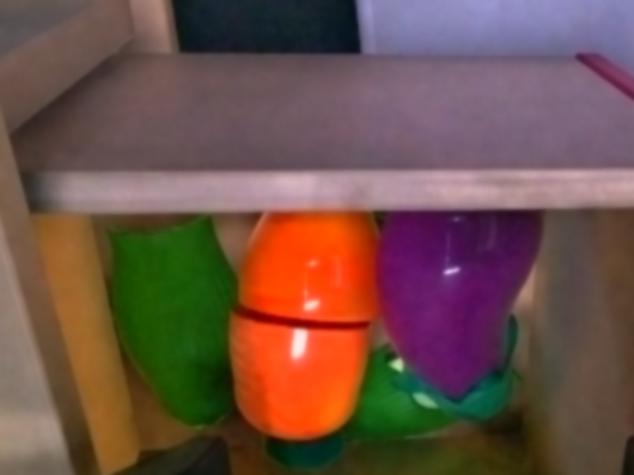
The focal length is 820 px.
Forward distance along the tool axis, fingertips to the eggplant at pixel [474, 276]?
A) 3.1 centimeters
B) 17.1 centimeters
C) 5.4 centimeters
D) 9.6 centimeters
C

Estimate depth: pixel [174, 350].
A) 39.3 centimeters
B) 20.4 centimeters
B

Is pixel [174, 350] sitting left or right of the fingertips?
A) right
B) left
B

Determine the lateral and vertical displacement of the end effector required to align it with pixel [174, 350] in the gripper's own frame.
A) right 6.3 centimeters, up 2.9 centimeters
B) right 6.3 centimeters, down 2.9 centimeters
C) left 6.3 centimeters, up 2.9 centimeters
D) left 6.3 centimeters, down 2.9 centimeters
D

